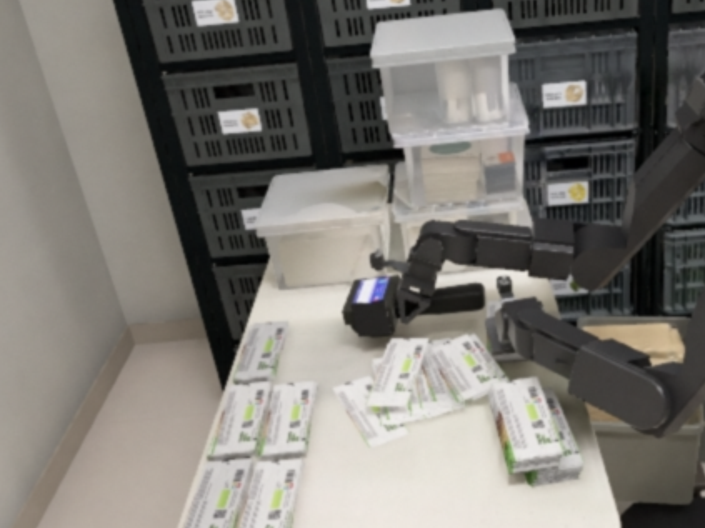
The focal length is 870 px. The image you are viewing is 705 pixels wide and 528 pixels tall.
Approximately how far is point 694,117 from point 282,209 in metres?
0.976

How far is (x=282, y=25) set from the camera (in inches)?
91.12

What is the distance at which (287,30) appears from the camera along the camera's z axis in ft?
7.607

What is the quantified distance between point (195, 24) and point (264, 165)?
41.1 cm

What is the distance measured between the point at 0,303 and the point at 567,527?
192.7cm

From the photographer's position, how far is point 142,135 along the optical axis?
10.295 ft

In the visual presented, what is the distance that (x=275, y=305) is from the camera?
200.2cm

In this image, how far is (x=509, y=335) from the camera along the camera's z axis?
4.892 ft

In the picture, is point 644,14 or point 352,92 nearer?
point 644,14

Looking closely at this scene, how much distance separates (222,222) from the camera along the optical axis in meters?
2.599

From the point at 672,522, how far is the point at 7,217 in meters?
2.064

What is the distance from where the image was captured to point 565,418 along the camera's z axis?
1.468 meters

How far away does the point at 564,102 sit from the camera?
229.9 centimetres

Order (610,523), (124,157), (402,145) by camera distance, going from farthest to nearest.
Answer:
(124,157) → (402,145) → (610,523)

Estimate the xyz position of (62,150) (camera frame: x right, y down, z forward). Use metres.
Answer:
(-0.988, -0.385, 3.134)

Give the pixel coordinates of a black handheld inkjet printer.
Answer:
(372, 298)

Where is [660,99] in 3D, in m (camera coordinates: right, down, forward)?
(0.818, -0.439, 2.262)

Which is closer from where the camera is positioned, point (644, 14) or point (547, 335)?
point (547, 335)

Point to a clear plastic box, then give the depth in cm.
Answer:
(429, 170), 189.9 cm
